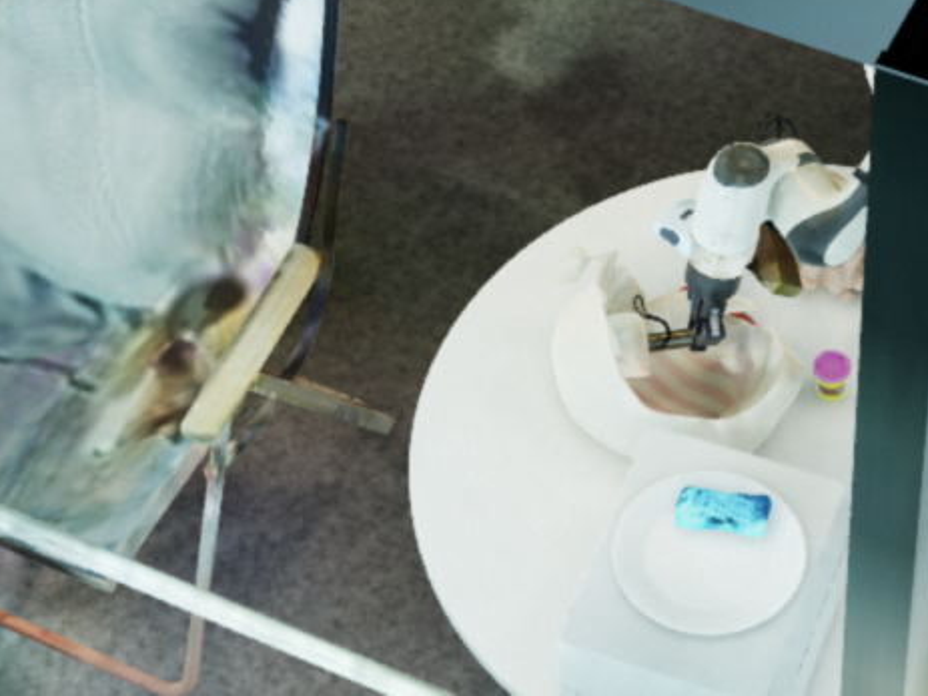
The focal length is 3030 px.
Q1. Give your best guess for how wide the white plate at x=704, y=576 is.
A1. Close to 0.8 ft.

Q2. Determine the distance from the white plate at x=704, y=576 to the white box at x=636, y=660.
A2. Somewhere around 0.5 ft.

